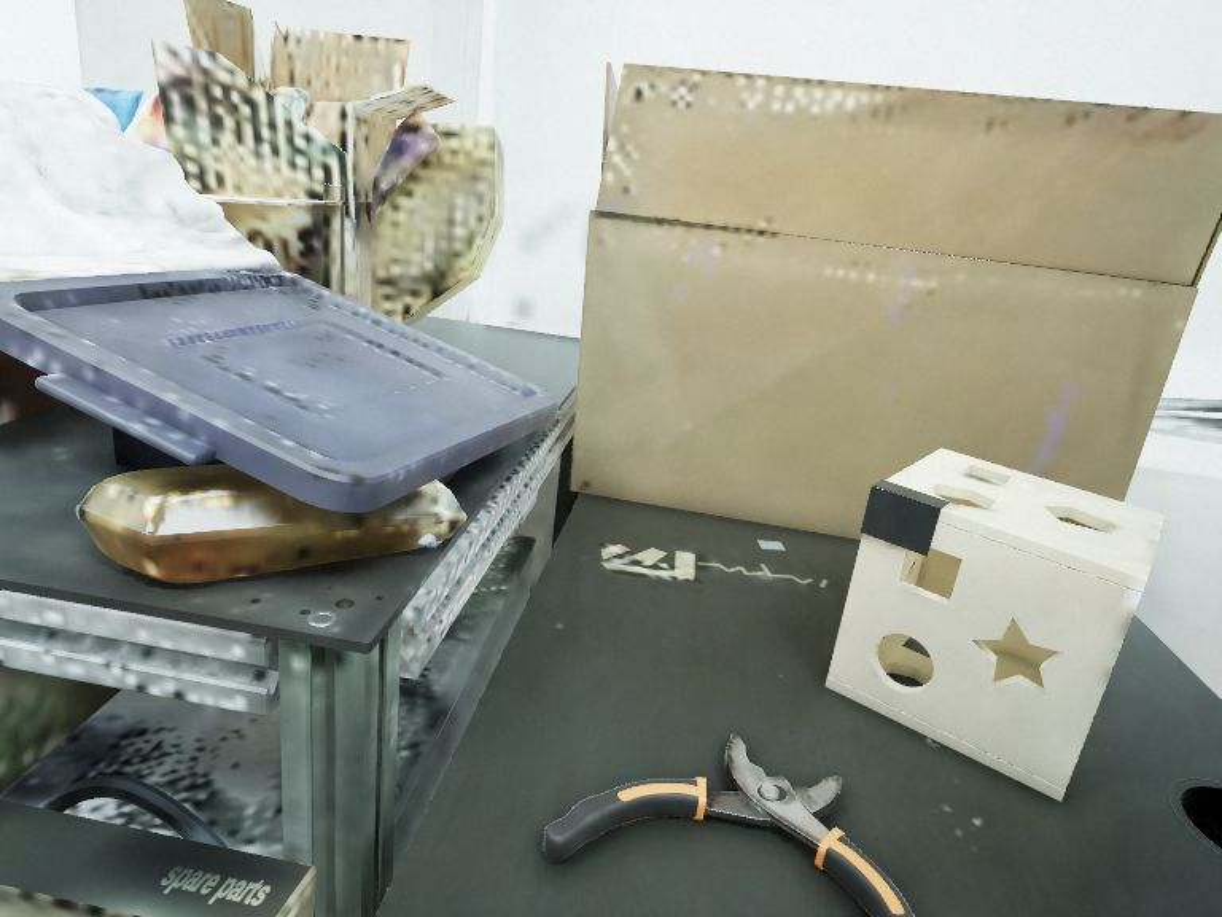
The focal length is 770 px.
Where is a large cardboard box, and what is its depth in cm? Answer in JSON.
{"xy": [732, 230], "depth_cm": 66.4}
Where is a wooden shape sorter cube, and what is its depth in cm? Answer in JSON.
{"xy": [1073, 581], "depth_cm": 40.4}
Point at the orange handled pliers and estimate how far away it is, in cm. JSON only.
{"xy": [774, 809], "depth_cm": 38.1}
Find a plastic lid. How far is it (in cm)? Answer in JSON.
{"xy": [363, 422], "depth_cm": 45.6}
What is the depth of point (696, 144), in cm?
64.6
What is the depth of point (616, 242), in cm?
68.3
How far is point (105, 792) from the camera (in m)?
0.438
